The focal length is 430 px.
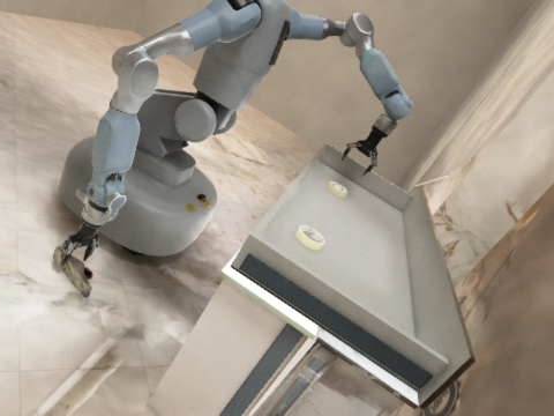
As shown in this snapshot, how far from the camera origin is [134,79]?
1.037 metres

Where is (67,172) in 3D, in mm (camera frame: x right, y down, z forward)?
(-736, -124, 1469)

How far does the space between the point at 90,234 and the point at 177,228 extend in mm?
317

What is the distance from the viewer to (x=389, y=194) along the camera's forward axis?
2.075m

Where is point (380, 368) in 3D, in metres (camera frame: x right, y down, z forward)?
(0.219, 0.340, 0.943)

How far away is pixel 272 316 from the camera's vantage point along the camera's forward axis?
0.945m

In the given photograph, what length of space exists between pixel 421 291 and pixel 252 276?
0.572m

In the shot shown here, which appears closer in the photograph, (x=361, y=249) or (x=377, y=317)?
(x=377, y=317)

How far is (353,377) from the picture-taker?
3.087 feet

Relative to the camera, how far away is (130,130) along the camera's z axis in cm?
113.6

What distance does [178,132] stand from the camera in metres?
1.459

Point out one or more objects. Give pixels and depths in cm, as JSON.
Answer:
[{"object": "cream tape roll", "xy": [311, 242], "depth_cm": 122.5}, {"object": "grey hand plane", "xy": [79, 275], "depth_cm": 129.1}]

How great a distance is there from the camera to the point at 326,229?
1.415m

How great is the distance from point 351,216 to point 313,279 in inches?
30.64

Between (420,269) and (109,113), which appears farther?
(420,269)

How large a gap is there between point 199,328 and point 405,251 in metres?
0.922

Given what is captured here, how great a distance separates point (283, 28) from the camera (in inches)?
54.26

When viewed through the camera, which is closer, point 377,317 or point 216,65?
point 377,317
